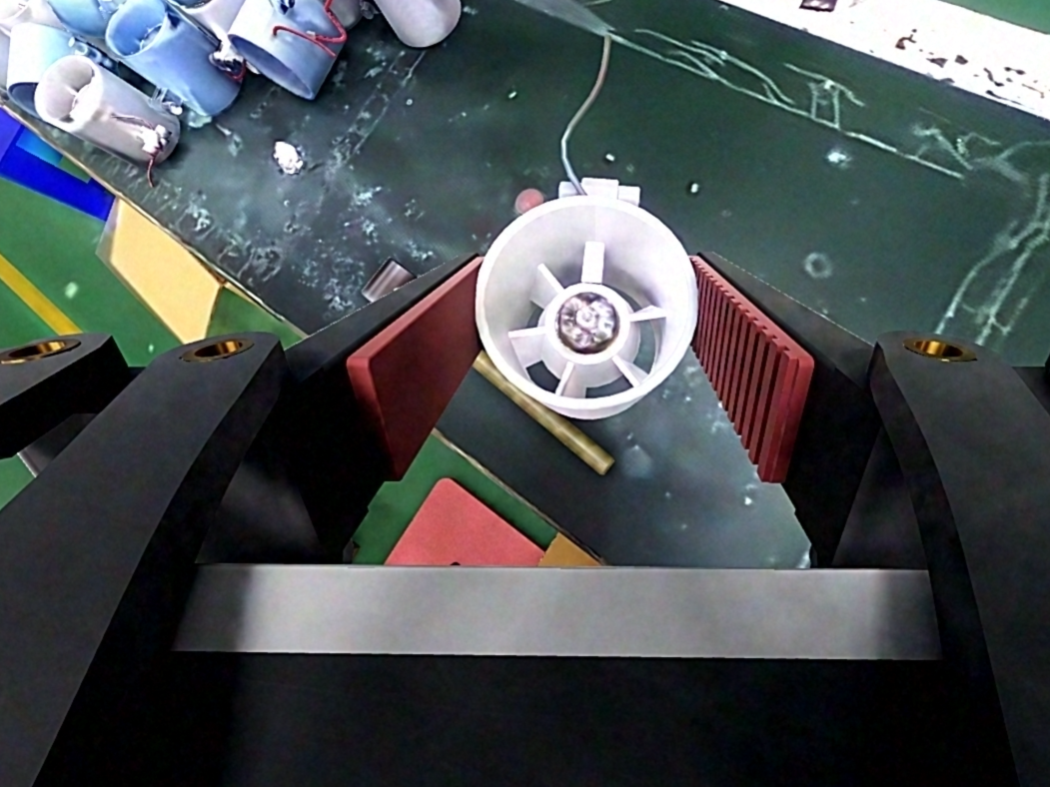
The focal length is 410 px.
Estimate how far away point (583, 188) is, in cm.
12.4
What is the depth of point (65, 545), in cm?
2.1
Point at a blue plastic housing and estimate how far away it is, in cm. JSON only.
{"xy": [181, 55], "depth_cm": 31.0}
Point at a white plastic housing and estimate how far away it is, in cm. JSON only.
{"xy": [546, 249], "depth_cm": 12.6}
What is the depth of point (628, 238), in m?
0.120
